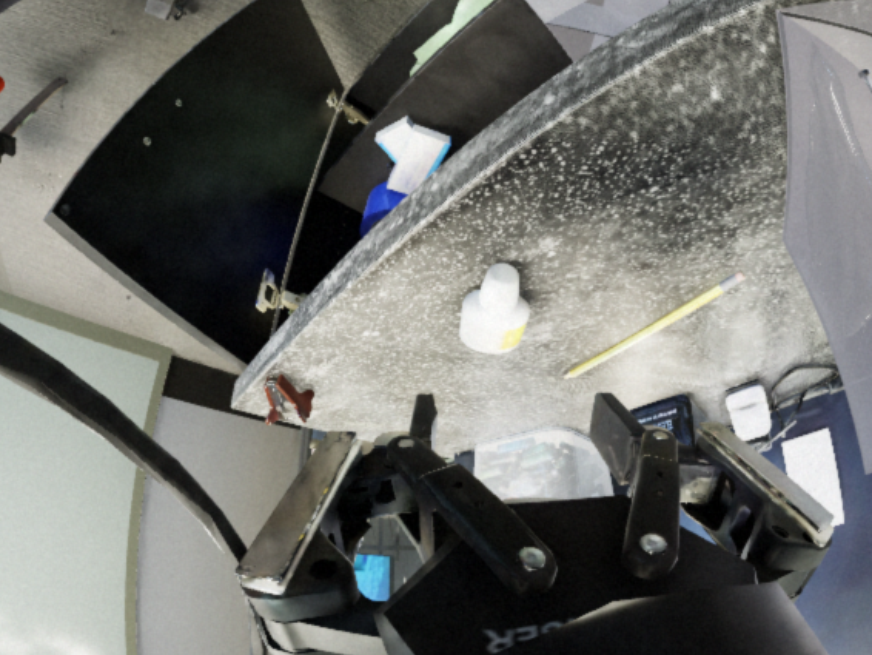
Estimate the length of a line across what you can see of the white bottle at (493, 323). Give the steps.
Physical size ~ 4.1 cm
Edge pixels: (460, 318), (525, 328)
Apparent size = sqrt((525 - 460)**2 + (328 - 318)**2) = 66 px
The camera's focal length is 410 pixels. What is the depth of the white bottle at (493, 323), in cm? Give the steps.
Depth = focal length * physical size / apparent size = 410 * 4.1 / 66 = 25.5 cm
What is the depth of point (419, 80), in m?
0.432
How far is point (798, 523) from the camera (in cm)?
7.0
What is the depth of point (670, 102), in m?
0.121
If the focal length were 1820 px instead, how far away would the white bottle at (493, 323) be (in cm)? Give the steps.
Depth = focal length * physical size / apparent size = 1820 * 4.1 / 66 = 113.1 cm
